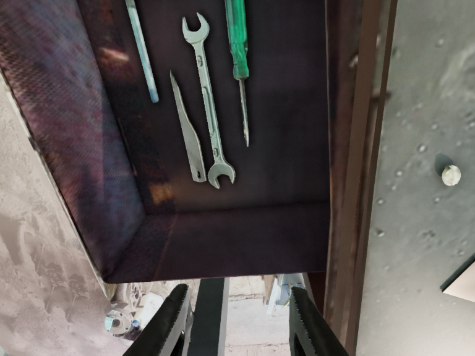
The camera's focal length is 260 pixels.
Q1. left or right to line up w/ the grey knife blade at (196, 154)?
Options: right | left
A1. left

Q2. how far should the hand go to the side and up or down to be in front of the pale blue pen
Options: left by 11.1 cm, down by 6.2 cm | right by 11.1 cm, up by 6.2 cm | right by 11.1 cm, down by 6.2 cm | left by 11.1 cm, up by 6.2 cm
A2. left by 11.1 cm, up by 6.2 cm

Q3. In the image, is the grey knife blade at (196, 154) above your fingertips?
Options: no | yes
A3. yes

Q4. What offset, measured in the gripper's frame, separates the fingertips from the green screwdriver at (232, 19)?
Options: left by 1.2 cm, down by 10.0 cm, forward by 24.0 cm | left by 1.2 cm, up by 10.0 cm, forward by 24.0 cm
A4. left by 1.2 cm, up by 10.0 cm, forward by 24.0 cm

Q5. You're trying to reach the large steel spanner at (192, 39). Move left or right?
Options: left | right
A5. left

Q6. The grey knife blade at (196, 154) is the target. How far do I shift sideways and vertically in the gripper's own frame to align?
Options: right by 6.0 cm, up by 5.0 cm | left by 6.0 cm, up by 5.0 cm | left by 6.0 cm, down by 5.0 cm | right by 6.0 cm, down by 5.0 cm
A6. left by 6.0 cm, down by 5.0 cm

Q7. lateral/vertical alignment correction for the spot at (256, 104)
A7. Right by 1.5 cm, up by 1.2 cm.

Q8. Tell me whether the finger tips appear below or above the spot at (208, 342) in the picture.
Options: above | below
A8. above

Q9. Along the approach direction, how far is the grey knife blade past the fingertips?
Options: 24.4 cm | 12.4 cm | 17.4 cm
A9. 24.4 cm

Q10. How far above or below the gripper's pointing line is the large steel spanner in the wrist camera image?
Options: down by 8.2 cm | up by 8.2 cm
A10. up by 8.2 cm

